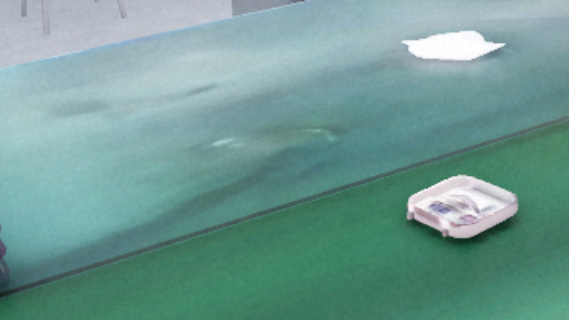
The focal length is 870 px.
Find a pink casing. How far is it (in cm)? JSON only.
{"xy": [456, 203], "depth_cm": 44.0}
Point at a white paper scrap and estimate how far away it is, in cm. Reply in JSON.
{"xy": [466, 42], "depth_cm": 66.2}
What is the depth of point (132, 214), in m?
0.468
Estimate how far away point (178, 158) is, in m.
0.527
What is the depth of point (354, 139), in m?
0.528
